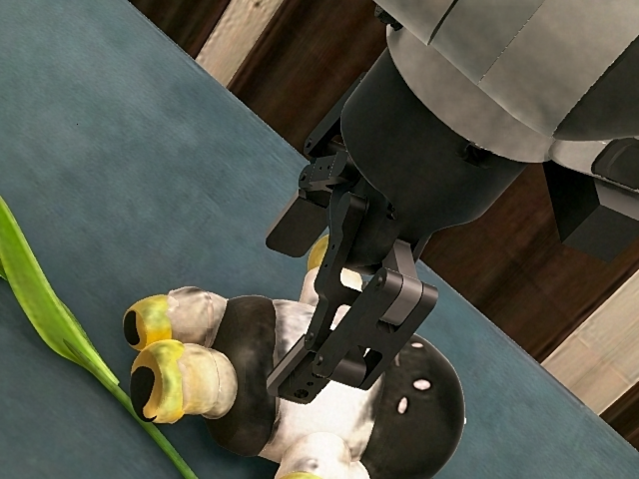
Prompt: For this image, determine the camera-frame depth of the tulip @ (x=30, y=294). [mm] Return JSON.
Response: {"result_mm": 610}

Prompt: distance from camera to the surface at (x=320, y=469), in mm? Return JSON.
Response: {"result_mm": 587}

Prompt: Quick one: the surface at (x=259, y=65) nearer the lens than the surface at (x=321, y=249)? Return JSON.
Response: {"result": false}

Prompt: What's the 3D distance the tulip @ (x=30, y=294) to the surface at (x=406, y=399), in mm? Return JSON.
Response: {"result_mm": 190}

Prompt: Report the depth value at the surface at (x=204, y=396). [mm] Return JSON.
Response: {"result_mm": 594}

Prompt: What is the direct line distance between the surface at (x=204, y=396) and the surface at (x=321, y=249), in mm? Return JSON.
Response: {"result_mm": 122}

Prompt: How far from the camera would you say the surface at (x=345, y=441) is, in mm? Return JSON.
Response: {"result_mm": 610}

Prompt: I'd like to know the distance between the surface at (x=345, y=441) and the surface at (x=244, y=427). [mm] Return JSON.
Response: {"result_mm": 50}

